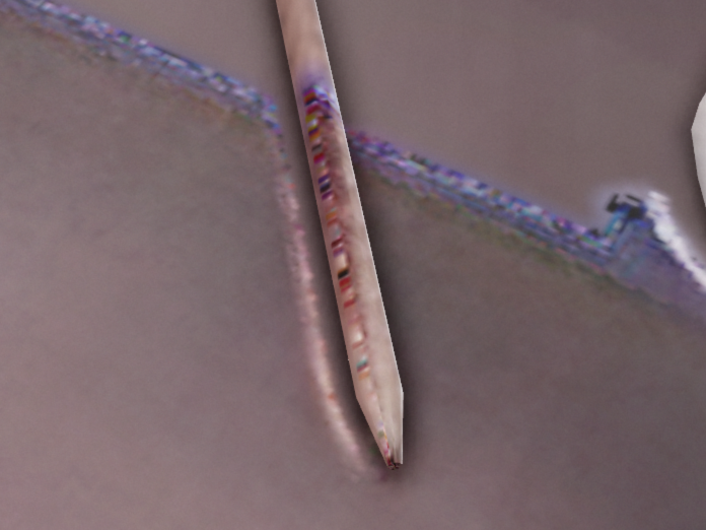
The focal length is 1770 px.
Query: The pinkish-brown pen seen at 338,227 to pixel 336,45, how far?
A) 5.5 cm
B) 25.7 cm
C) 11.9 cm
D) 2.6 cm
Result: A) 5.5 cm
Query: Pixel 155,186 to pixel 102,78, how far?
A) 3.0 cm
B) 1.5 cm
Result: A) 3.0 cm
Query: Pixel 462,2 to pixel 650,265, how far?
A) 4.1 cm
B) 1.3 cm
C) 2.3 cm
D) 7.5 cm
Result: D) 7.5 cm
